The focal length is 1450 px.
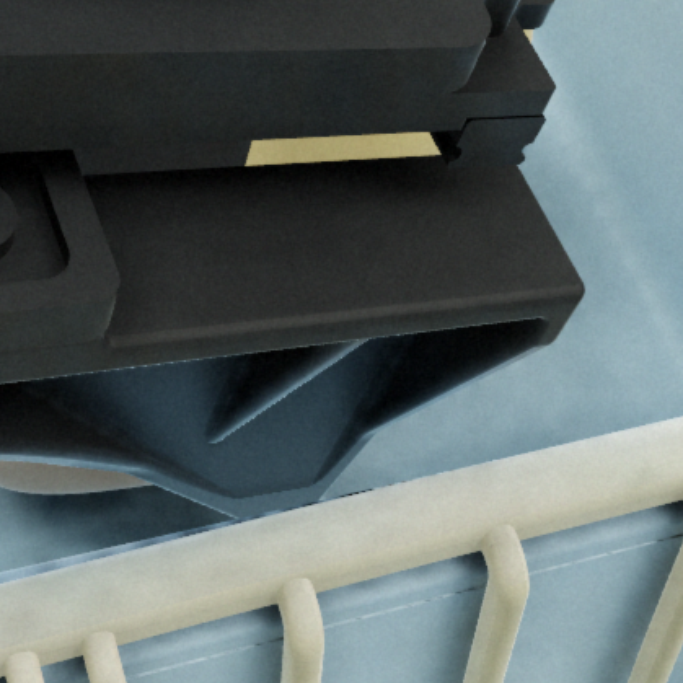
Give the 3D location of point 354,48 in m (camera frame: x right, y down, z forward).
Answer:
(0.001, -0.025, 0.125)

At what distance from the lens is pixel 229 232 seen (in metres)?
0.140

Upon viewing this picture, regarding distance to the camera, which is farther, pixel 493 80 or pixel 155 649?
pixel 155 649

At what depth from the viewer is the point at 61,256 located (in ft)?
0.415

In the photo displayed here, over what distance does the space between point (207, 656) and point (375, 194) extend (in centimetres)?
5.5

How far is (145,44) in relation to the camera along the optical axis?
117 millimetres

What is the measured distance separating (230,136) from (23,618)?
0.186 ft

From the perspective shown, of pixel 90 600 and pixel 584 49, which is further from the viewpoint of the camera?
pixel 584 49

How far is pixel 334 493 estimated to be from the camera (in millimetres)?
236

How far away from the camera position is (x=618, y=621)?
0.625ft

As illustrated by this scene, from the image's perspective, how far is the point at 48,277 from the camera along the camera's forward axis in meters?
0.124

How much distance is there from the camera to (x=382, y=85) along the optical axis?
0.426 ft

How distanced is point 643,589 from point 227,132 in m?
0.091

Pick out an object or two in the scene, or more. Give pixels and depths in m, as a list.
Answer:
- yellow dish rack [209,568]: 0.156 m

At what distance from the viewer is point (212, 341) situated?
0.132 m

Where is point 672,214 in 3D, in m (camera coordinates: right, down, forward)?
(0.059, -0.023, 0.258)

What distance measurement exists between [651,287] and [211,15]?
0.525ft

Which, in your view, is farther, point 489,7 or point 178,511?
point 178,511
